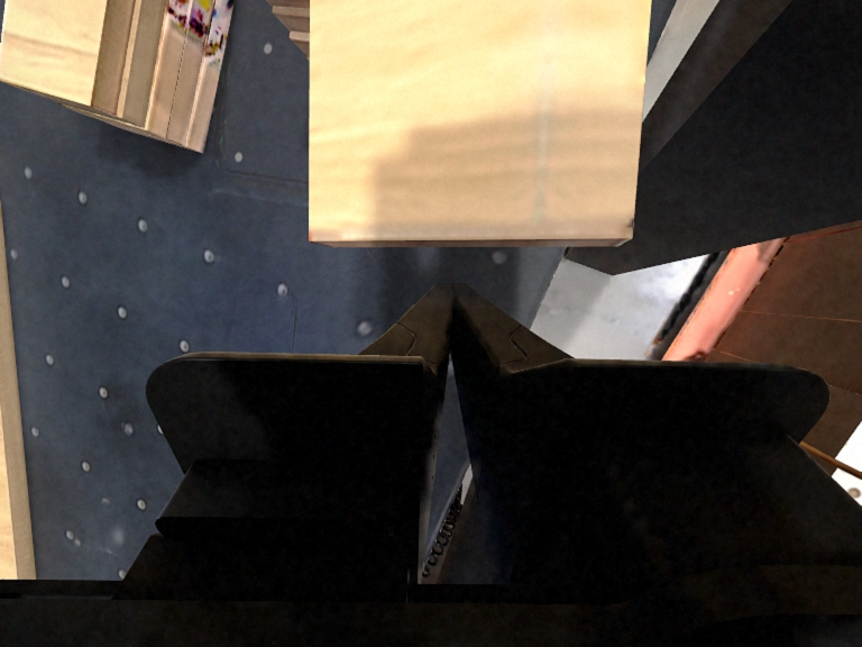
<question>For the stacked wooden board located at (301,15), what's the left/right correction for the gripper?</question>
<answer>71 mm left.</answer>
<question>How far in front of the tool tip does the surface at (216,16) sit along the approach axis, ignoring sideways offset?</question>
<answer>257 mm.</answer>
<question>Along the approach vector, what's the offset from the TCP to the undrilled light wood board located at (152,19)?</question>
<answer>213 mm.</answer>
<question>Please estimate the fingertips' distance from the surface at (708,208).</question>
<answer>345 mm.</answer>
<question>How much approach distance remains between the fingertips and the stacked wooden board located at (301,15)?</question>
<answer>147 mm.</answer>
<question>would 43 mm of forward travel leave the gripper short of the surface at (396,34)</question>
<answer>No.</answer>
